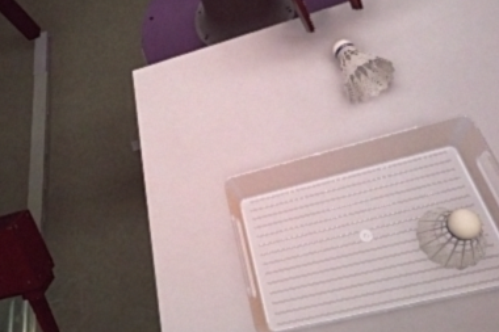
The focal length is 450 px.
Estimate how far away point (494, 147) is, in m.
0.48
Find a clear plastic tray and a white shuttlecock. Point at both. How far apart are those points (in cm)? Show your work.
Clear plastic tray: pixel (338, 231), depth ~ 48.0 cm
White shuttlecock: pixel (348, 49), depth ~ 55.2 cm
Difference across the image ~ 20.9 cm
Depth difference = 55.2 - 48.0 = 7.2 cm
Total distance = sqrt(difference across the image**2 + depth difference**2) = sqrt(20.9**2 + 7.2**2) = 22.1 cm
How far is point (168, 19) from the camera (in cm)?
118.7
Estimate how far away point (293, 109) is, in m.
0.56
